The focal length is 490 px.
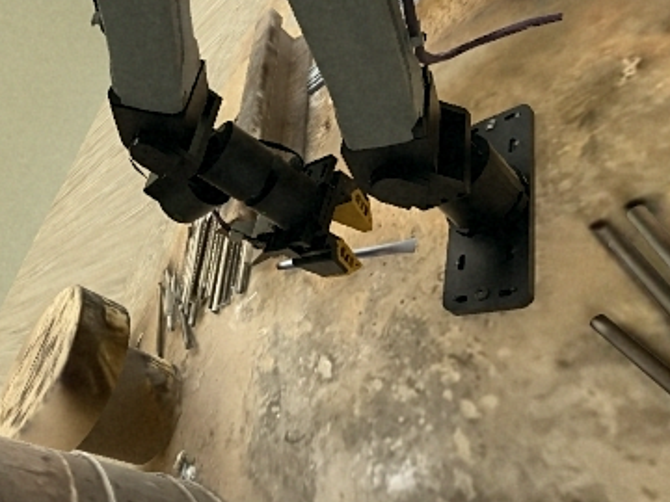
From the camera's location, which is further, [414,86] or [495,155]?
[495,155]

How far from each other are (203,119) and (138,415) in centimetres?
40.4

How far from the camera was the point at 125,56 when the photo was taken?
1.041 feet

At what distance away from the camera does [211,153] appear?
41.3 cm

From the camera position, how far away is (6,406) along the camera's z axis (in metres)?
0.569

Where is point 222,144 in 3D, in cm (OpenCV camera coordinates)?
(-10.1, -9.3, 41.1)

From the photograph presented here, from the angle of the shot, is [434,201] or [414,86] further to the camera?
[434,201]

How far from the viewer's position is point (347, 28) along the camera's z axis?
0.945ft

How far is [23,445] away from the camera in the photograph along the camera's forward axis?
15.53 inches

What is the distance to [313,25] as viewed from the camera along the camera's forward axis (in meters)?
0.288

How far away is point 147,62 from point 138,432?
483 millimetres

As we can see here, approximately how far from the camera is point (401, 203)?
389 millimetres

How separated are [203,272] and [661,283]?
0.594m

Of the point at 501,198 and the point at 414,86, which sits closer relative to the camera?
the point at 414,86

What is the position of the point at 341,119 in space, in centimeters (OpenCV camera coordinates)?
(0.0, -9.1, 34.6)

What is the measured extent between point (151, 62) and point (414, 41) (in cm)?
17.1

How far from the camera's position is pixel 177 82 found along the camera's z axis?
0.336m
